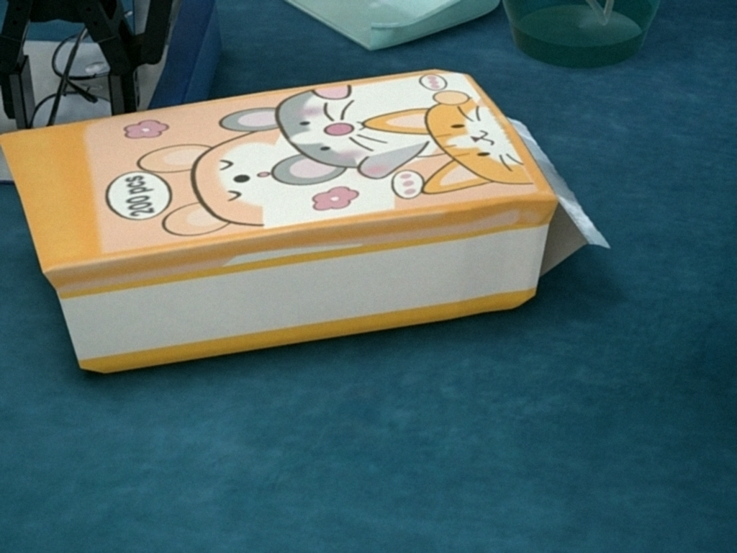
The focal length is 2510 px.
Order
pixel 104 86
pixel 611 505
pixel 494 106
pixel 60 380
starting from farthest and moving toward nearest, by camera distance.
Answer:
pixel 104 86 → pixel 494 106 → pixel 60 380 → pixel 611 505

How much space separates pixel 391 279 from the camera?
124.6 cm

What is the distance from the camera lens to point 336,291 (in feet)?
4.072

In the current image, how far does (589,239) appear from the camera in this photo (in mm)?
1271

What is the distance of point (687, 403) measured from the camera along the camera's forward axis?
1218mm

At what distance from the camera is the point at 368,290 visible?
1246 millimetres

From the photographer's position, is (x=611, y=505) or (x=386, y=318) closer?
(x=611, y=505)

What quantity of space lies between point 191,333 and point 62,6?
0.743ft

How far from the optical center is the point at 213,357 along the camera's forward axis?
124.9 centimetres

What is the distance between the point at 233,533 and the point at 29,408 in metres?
0.139

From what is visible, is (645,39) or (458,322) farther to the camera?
(645,39)

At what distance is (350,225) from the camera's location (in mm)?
1217

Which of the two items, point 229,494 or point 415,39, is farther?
point 415,39

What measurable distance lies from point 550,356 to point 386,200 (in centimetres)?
11.4

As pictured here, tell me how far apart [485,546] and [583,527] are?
4.7cm

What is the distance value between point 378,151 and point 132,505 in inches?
9.18

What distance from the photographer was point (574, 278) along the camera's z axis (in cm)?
130.7

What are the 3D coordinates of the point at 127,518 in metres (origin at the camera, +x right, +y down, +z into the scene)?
(-0.110, 0.110, 1.147)

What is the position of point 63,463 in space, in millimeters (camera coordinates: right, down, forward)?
(-143, 88, 1180)

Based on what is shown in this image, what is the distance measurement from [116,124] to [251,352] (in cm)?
14.2

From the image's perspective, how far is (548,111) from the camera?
4.750ft

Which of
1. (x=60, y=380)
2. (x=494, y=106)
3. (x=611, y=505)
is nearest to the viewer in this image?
(x=611, y=505)

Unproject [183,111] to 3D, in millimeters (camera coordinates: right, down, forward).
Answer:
(-96, -85, 1303)
